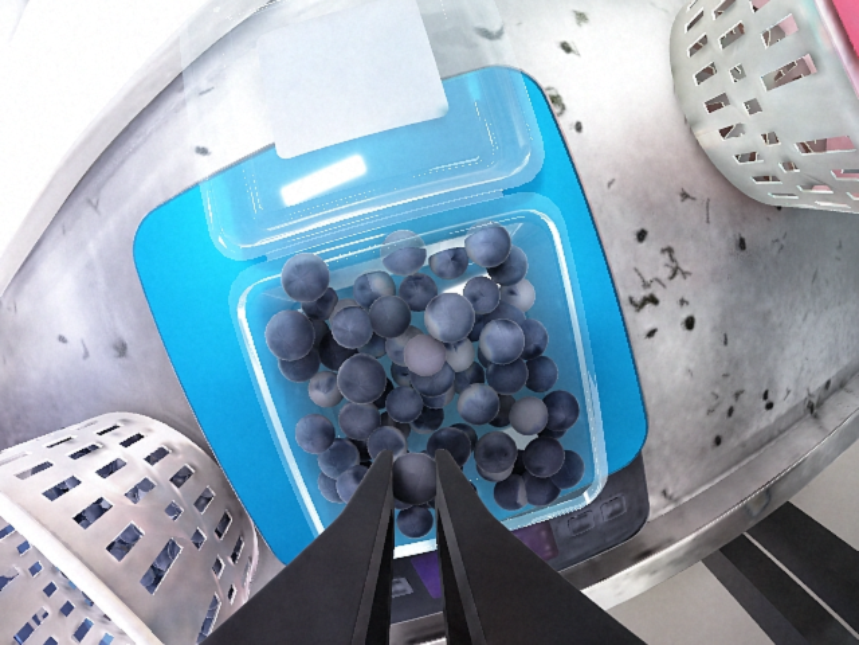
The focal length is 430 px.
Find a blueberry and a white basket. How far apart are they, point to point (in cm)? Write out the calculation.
Blueberry: at (387, 311), depth ≈ 13.0 cm
White basket: at (193, 578), depth ≈ 13.3 cm
Offset across the image ≈ 13.3 cm
Depth offset = 13.3 − 13.0 = 0.3 cm
Straight-line distance = √(offset across the image² + depth offset²) = √(13.3² + 0.3²) = 13.3 cm
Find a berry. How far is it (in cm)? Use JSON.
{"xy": [419, 468], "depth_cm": 10.0}
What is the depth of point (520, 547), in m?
0.061
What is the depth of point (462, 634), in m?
0.077
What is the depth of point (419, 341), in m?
0.131
